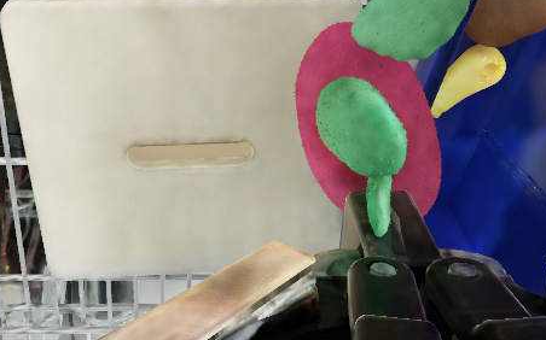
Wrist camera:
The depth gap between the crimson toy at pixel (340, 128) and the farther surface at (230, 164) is 18.8 cm.
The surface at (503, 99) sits 44.2 cm from the camera.
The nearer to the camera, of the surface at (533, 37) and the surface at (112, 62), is the surface at (112, 62).
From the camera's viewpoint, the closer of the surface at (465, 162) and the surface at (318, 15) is the surface at (318, 15).
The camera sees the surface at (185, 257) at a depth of 35.6 cm.
